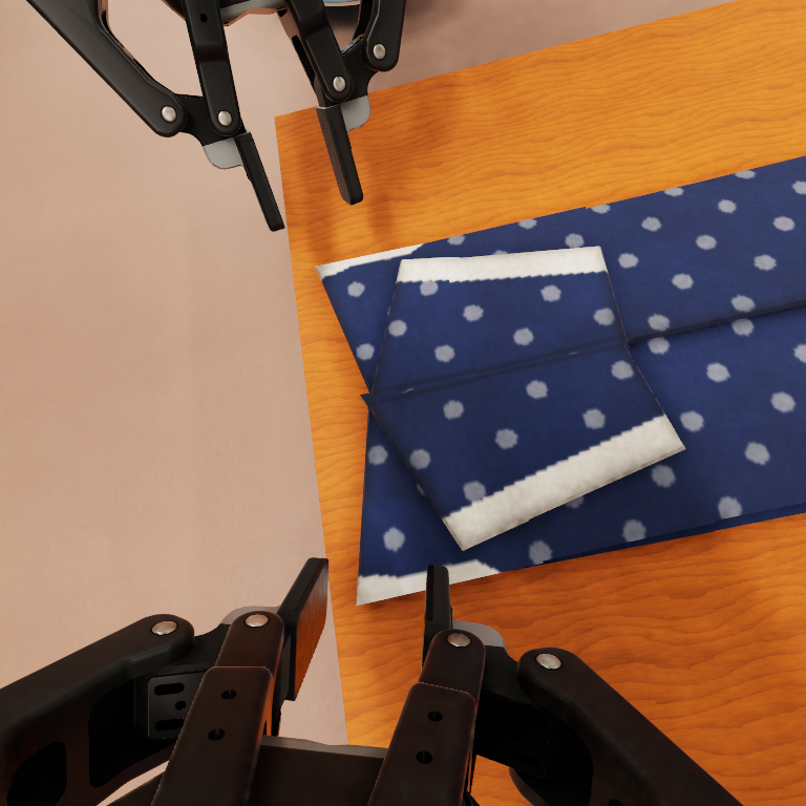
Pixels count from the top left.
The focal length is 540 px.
* **estimated depth of the polka dot cloth at (575, 367):** 22.7 centimeters
* **the surface at (663, 170) depth along approach from fingertips:** 14.5 centimeters
* **closest to claw, the surface at (403, 132) or the surface at (664, 484):** The surface at (664, 484)
* **fingertip aim correction toward the polka dot cloth at (575, 367):** Right: 7.6 centimeters, up: 6.5 centimeters
* **lateral correction for the surface at (663, 170):** Right
* **the surface at (663, 170) up/down from approach axis (gripper frame):** Up: 16.4 centimeters
